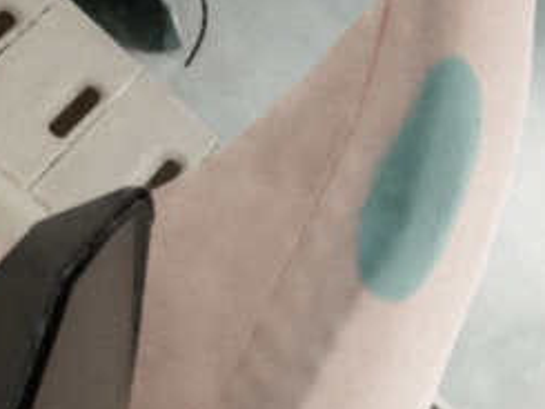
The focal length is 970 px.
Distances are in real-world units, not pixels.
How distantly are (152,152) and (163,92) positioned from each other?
102 millimetres

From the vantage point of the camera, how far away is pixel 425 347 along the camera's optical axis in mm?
131

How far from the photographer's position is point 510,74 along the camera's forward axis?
0.449 ft

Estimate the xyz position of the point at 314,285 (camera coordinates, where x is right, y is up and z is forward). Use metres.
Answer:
(0.005, -0.010, 0.117)

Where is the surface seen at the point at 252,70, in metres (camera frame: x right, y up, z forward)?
(-0.039, 0.283, 2.072)

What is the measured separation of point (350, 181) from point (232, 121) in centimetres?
190.5

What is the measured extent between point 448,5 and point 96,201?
5.1 cm

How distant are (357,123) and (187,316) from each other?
76 mm

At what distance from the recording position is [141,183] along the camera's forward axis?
4.790 ft

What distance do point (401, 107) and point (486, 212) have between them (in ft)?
0.091

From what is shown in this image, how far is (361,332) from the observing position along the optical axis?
0.117 metres

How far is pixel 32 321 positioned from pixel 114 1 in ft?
5.650

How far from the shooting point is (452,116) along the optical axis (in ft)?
0.406

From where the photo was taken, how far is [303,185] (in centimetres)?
18.6

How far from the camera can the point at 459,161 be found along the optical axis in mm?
125

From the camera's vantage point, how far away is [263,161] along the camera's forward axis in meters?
0.201

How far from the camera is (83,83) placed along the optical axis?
1466mm

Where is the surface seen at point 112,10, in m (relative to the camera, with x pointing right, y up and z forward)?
(-0.283, 0.346, 1.785)
